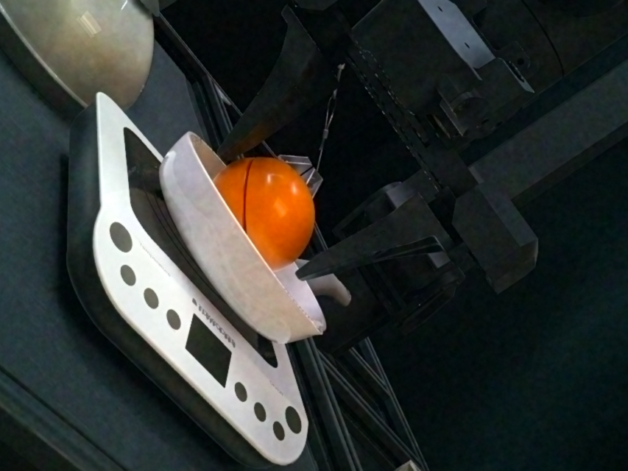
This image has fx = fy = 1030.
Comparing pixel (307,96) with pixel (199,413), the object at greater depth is pixel (307,96).
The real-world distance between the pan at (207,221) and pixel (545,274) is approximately 21 inches.
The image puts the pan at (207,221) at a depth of 18 inches.
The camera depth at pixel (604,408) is 32 inches.
